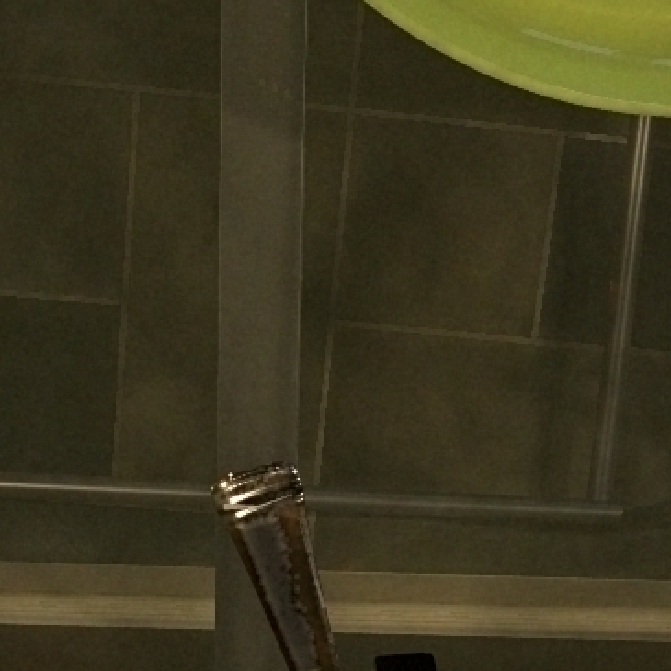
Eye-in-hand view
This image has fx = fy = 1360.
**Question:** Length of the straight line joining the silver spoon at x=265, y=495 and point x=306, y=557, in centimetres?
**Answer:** 1.5 cm

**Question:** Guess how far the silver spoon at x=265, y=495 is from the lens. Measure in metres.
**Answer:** 0.265 m

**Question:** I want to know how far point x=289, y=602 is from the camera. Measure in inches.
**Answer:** 10.5 in

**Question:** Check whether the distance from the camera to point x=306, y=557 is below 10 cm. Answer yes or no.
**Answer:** No

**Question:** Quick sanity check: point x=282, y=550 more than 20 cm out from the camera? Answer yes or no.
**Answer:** Yes

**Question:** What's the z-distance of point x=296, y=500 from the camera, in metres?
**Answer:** 0.265 m

